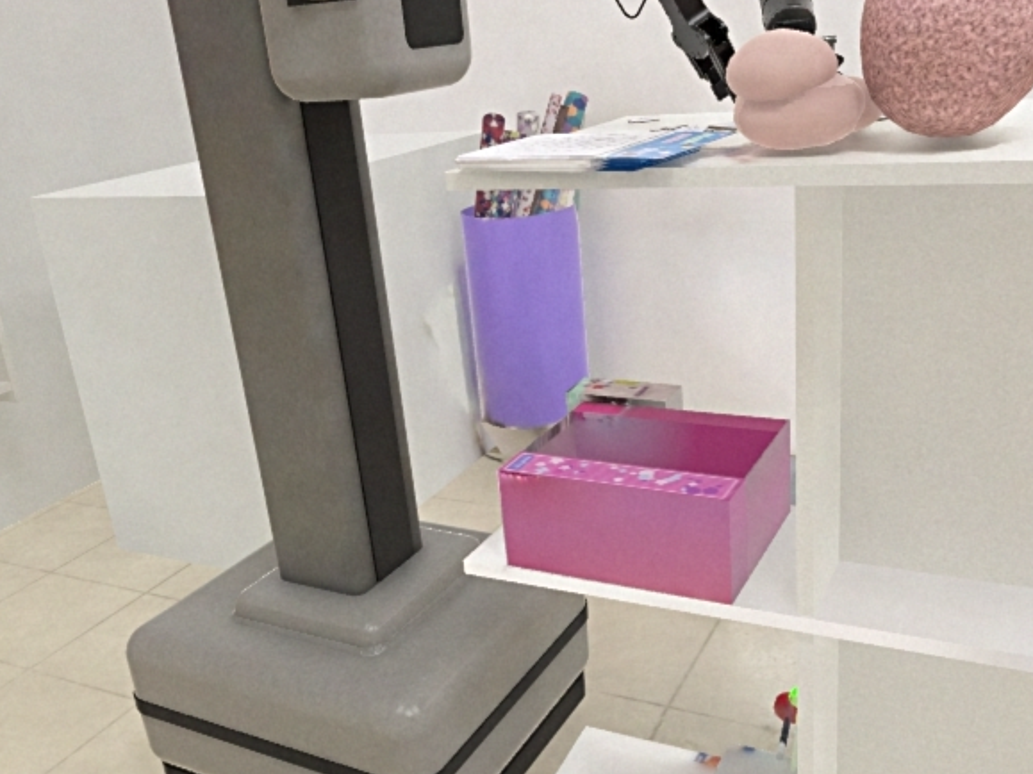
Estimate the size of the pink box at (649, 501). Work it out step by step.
Real span ≈ 32.6 cm
Edges: (498, 488), (788, 514)
Apparent span = √((788 - 498)² + (514 - 488)²) = 291 px
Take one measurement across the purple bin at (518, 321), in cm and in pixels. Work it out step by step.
Real span ≈ 28.8 cm
Edges: (471, 320), (584, 308)
Apparent span = √((584 - 471)² + (320 - 308)²) = 114 px
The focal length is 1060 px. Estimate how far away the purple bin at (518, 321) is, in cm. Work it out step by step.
Distance = focal length · real span / apparent span = 1060 · 28.8 / 114 = 267.8 cm
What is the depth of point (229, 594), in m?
1.632
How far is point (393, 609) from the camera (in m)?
1.482
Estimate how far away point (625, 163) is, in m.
0.832
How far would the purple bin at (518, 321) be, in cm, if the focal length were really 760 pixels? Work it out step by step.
Distance = focal length · real span / apparent span = 760 · 28.8 / 114 = 192.0 cm
